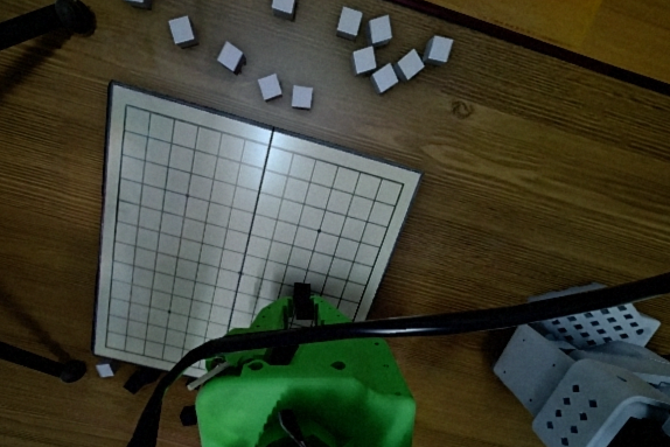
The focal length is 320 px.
Fingertips: closer than 30 cm to the white cube at pixel (378, 34)? Yes or no? -> yes
